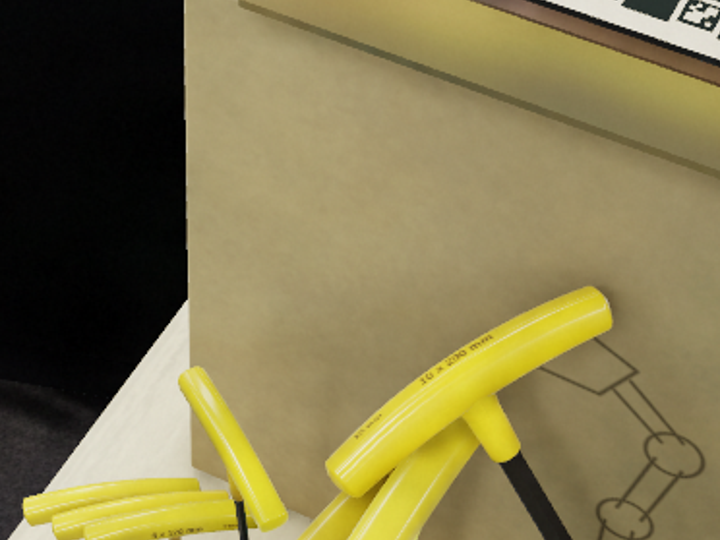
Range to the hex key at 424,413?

0.8 metres

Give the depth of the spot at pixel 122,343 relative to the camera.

2.2 metres

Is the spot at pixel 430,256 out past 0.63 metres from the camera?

yes

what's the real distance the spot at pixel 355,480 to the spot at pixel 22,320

1.5 metres

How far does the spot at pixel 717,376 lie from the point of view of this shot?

0.8 metres

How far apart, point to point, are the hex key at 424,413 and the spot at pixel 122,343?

1.4 metres

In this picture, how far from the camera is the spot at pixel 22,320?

2.2 metres

